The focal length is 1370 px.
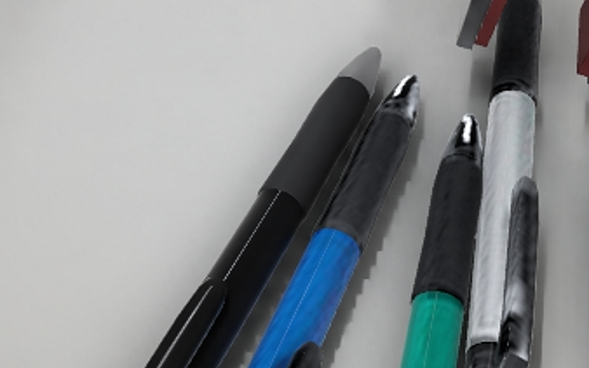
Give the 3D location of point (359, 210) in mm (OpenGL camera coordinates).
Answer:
(13, -5, -269)

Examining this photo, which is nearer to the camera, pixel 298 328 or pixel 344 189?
pixel 298 328

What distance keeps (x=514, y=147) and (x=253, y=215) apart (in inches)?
2.48

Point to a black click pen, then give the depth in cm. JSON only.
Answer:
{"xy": [190, 358], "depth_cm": 23.5}

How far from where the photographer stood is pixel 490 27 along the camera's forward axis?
294mm

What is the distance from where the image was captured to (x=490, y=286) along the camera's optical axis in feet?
0.870

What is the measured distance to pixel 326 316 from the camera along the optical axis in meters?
0.253

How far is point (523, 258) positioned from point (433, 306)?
0.84 inches

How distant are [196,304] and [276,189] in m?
0.037

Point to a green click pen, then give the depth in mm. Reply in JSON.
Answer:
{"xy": [448, 229], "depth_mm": 272}

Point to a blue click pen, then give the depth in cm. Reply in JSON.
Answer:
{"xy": [375, 159], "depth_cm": 27.9}

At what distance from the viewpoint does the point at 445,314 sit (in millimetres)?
257

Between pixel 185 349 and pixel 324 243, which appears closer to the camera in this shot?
pixel 185 349

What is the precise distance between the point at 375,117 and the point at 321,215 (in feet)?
0.100

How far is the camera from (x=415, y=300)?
262 mm

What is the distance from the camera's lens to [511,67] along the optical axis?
1.014 ft

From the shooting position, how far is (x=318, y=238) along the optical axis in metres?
0.264

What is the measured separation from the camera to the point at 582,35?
304mm

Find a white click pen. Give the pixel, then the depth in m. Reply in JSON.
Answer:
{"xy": [511, 75], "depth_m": 0.307}

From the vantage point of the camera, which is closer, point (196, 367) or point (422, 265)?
point (196, 367)

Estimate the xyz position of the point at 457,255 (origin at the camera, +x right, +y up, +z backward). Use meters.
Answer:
(0.032, -0.014, -0.267)
